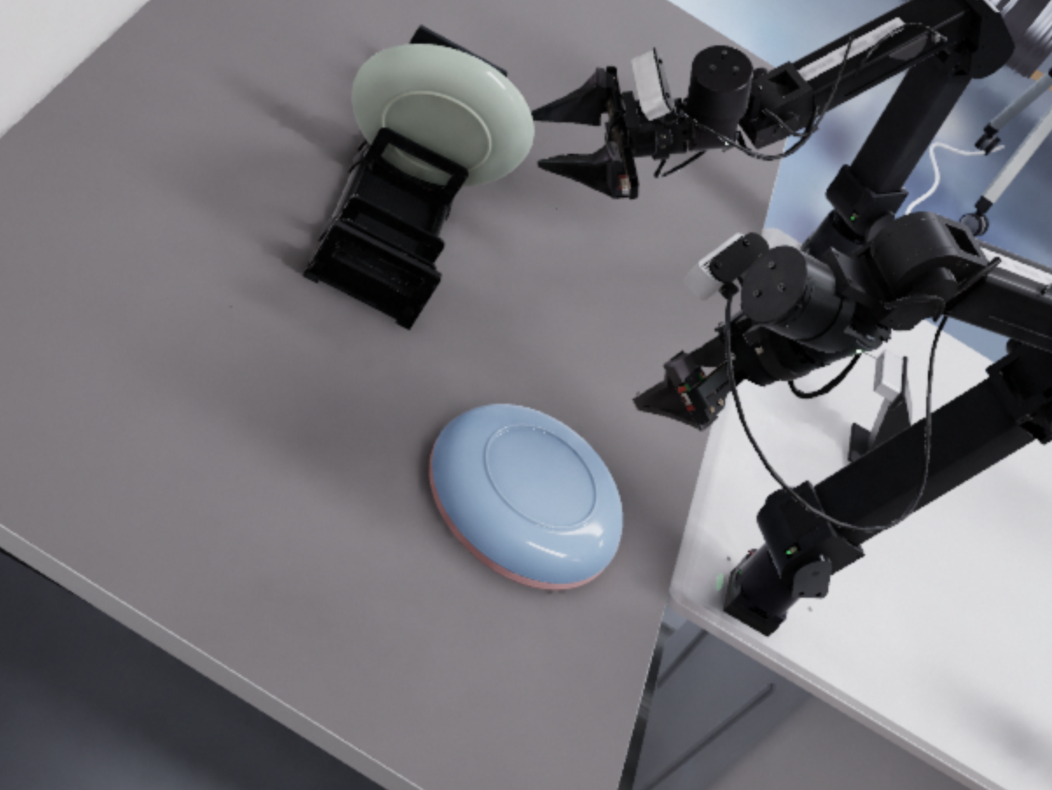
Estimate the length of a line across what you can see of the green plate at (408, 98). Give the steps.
Physical size ≈ 19.4 cm
Edges: (359, 69), (529, 150)
Size in the image = sqrt((529 - 359)^2 + (150 - 69)^2) = 188 px
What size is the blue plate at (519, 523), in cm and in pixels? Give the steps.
Physical size ≈ 19.3 cm
Edges: (454, 418), (603, 568)
Size in the image = sqrt((603 - 454)^2 + (568 - 418)^2) = 211 px
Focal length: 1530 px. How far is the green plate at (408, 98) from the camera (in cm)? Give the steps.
Distance = focal length * physical size / size in the image = 1530 * 19.4 / 188 = 157.9 cm
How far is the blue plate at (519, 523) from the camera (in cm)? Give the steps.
Distance = focal length * physical size / size in the image = 1530 * 19.3 / 211 = 139.9 cm
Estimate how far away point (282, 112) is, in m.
1.66
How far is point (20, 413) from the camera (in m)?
1.24
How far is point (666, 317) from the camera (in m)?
1.74
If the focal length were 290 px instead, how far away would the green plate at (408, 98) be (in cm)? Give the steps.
Distance = focal length * physical size / size in the image = 290 * 19.4 / 188 = 29.9 cm
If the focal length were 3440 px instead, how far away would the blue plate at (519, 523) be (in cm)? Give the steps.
Distance = focal length * physical size / size in the image = 3440 * 19.3 / 211 = 314.7 cm
